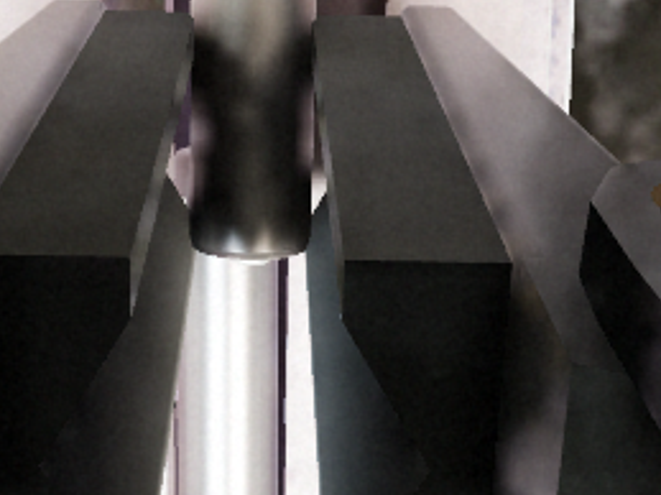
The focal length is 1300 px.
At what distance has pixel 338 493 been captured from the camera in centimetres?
7.2

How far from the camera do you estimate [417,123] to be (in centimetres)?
7.8

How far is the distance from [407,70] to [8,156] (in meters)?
0.032

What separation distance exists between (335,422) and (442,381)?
0.019 m

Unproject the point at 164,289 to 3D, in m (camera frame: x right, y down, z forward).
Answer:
(-0.012, 0.003, 0.094)

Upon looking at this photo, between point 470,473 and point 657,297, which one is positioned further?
point 470,473

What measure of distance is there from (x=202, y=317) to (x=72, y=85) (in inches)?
1.81

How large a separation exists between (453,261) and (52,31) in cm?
4.7

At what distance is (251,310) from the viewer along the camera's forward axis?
0.126 meters

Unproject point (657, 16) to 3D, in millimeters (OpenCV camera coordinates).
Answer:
(39, -28, 156)

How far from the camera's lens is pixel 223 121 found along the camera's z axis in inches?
4.07

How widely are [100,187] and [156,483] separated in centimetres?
1.9

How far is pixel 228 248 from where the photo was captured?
10.5 cm

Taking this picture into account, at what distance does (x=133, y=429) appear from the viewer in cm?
7.5

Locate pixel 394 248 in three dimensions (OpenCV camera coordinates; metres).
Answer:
(0.003, 0.000, 0.059)

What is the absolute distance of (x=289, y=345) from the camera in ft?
0.414

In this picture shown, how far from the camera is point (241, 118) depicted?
10.3 centimetres

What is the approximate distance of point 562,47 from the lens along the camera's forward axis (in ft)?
0.415
